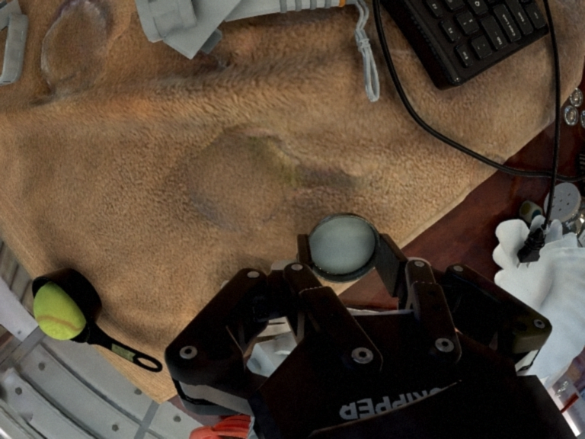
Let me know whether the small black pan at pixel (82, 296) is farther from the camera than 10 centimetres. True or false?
true
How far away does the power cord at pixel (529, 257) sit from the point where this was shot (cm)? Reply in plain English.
Roughly 20.2 centimetres from the viewpoint.
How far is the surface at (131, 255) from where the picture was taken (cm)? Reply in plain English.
About 24.1 centimetres from the camera.
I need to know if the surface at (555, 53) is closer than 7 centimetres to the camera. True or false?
false
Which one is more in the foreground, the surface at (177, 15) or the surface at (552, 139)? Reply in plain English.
The surface at (177, 15) is closest.
